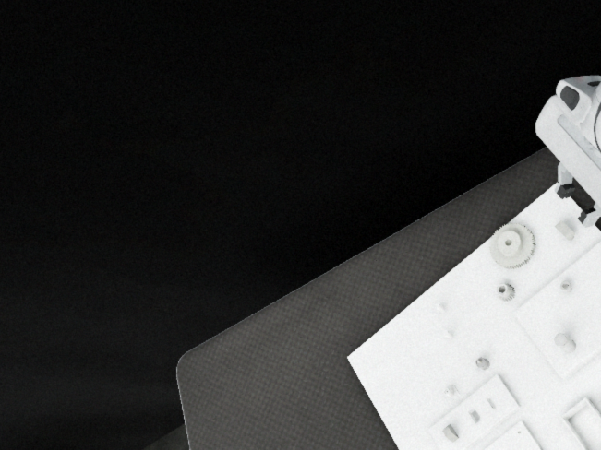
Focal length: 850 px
Tell me if the large grey gear at [506, 245] is wider than 100 mm. (yes/no)
Answer:
No.
How far off is the large grey gear at [506, 245] from whoever took this picture? Reply in plain English.
Answer:
In this image, the depth of the large grey gear at [506, 245] is roughly 1130 mm.
